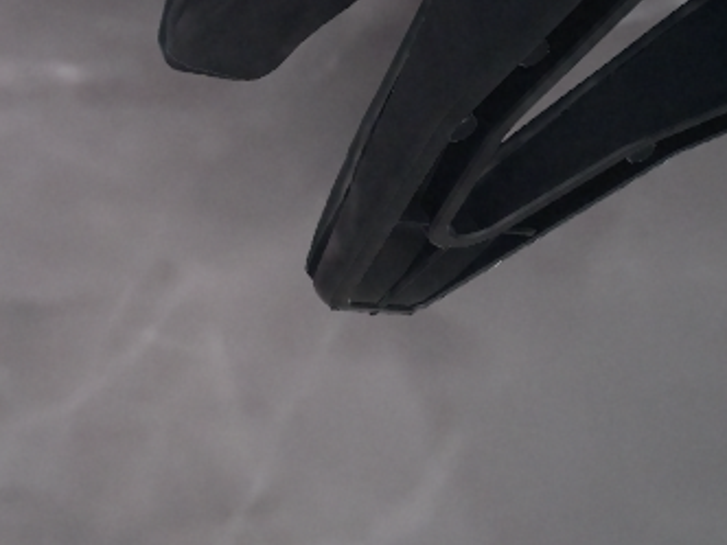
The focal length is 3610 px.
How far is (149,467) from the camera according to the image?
1.364 ft

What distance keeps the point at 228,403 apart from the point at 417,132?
0.287 feet

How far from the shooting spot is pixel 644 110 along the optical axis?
356 mm

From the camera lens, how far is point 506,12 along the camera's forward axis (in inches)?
12.71

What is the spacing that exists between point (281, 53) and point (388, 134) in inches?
1.78

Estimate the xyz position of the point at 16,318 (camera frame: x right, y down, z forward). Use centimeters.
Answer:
(-4.1, 0.5, 42.4)

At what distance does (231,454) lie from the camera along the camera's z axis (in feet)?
1.367

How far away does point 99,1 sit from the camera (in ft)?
1.458

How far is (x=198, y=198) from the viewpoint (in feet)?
1.418

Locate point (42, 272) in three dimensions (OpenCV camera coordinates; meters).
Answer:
(-0.038, 0.000, 0.427)

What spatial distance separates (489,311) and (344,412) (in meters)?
0.022

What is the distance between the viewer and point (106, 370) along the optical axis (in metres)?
0.421

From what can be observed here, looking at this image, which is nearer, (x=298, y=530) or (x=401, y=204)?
(x=401, y=204)

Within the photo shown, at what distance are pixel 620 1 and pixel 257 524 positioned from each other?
0.369 feet

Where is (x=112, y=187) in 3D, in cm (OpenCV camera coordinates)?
(-3.0, -1.0, 43.2)

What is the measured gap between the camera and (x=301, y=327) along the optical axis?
425mm

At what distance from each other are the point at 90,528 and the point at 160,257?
0.036m

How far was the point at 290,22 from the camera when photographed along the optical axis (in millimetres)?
383

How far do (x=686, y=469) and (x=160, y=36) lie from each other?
0.280ft

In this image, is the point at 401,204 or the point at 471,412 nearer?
the point at 401,204
